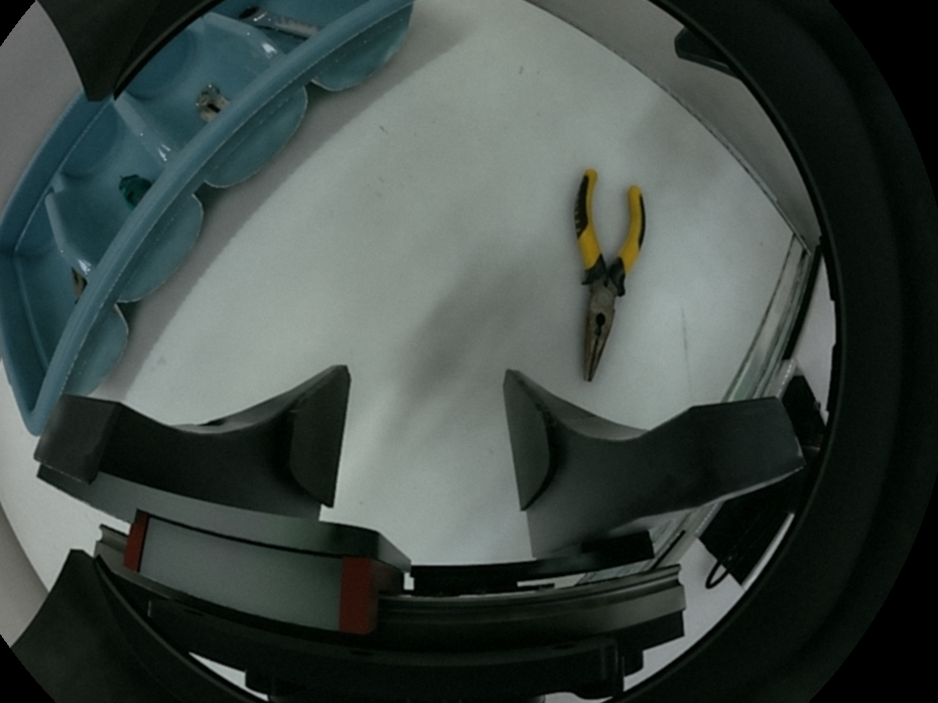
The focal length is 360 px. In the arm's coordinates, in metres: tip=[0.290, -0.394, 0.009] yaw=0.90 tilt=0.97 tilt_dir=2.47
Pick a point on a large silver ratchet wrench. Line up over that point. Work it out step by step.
Large silver ratchet wrench: at (290, 23)
Spot straight below the gripper: (430, 367)
Offset right in the picture ≈ -0.147 m
Offset up in the picture ≈ 0.357 m
Picture right, in the arm's axes = (cos(yaw), sin(yaw)) = (cos(0.90), sin(0.90)) = (0.622, 0.783)
Picture up, in the arm's axes = (-sin(yaw), cos(yaw)) = (-0.783, 0.622)
Move = offset right × picture right + offset up × picture up = -0.147 × (0.622, 0.783) + 0.357 × (-0.783, 0.622) = (-0.371, 0.107) m
Goal = tip + move = (0.290, -0.394) + (-0.371, 0.107) = (-0.081, -0.287) m
Length of the move = √((-0.371)² + 0.107²) = 0.386 m
Lined up already (within 0.02 m)? 0.386 ≥ 0.02, so no
